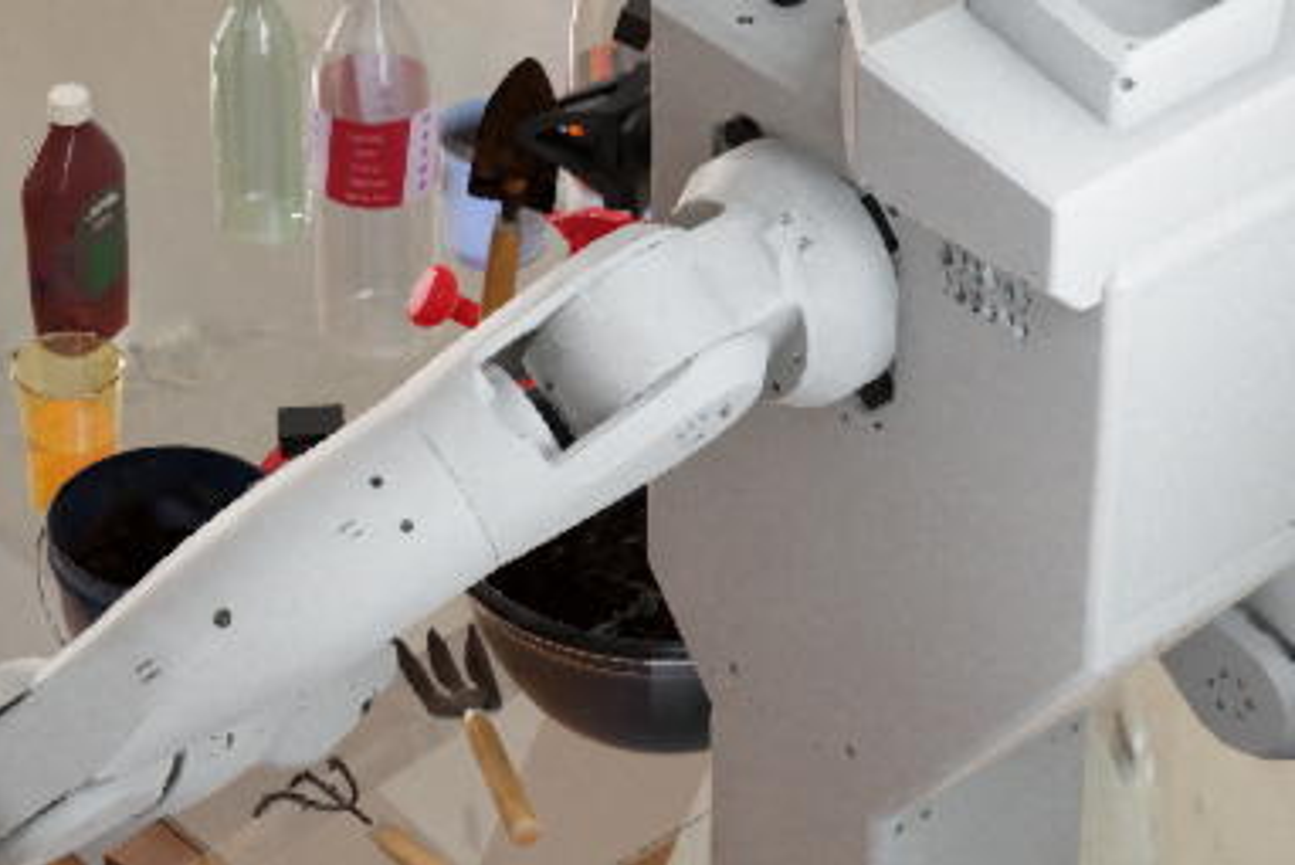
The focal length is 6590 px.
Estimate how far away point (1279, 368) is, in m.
3.727
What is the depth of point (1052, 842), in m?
4.126
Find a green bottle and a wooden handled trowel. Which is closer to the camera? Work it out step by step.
Green bottle: at (276, 191), depth ≈ 486.8 cm
Wooden handled trowel: at (489, 161), depth ≈ 433.3 cm
Comparison: 433.3 < 486.8
Closer to the camera: wooden handled trowel
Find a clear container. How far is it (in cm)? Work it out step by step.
Position in the image: (384, 198)
Edges: (312, 185), (440, 180)
Apparent size = sqrt((440 - 312)^2 + (185 - 180)^2) = 128 px
Physical size ≈ 9.1 cm
Distance = focal length * physical size / apparent size = 6590 * 9.1 / 128 = 468.5 cm
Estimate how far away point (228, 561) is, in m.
3.661
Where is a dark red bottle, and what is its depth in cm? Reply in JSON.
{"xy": [72, 262], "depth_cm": 474.6}
